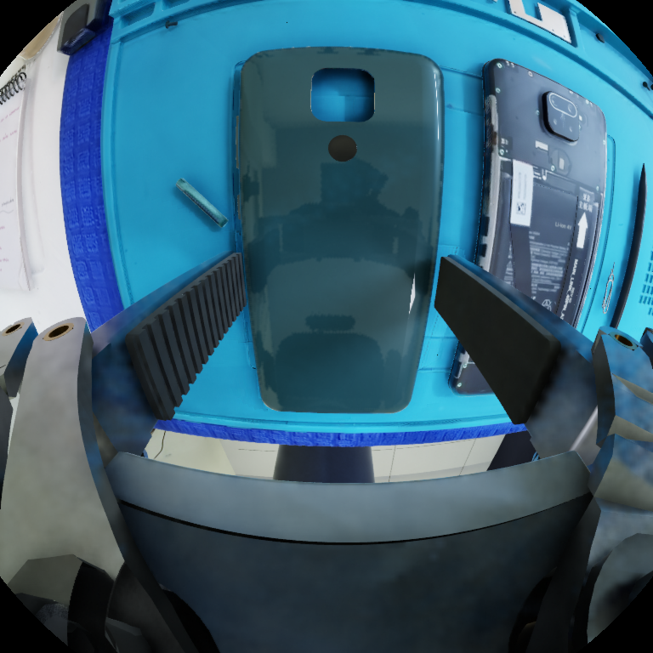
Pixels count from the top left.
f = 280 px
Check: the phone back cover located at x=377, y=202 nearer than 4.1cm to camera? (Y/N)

N.

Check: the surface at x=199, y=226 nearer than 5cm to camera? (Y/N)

N.

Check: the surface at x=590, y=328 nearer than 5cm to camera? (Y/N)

N.

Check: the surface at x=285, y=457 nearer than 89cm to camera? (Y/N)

Y.

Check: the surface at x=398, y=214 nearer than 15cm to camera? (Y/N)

Y.

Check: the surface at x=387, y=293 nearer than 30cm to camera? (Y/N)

Y.

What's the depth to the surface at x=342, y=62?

It's 6.8cm away.

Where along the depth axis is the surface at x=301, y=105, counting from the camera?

Looks like 7.7cm.

